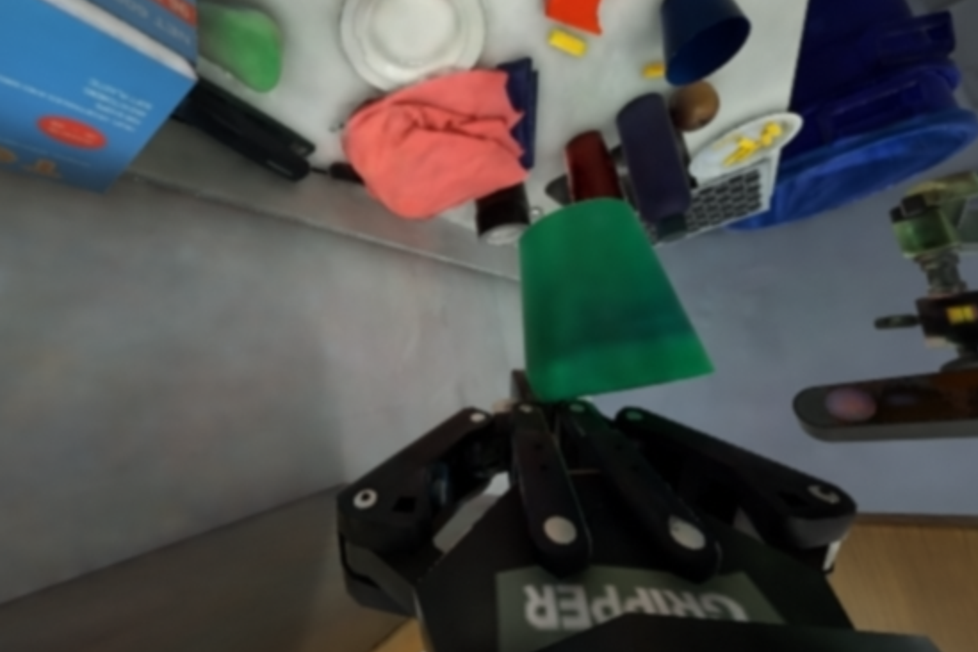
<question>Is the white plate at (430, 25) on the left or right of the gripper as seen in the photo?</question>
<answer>left</answer>
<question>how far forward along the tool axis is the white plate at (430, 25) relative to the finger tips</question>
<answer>29.5 cm</answer>
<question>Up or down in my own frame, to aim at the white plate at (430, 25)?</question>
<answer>up</answer>
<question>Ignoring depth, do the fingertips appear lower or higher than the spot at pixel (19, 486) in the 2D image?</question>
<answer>higher</answer>
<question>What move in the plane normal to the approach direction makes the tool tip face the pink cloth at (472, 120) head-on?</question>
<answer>1.7 cm to the left, then 22.2 cm up</answer>
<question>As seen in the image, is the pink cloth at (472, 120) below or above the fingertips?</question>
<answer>above</answer>
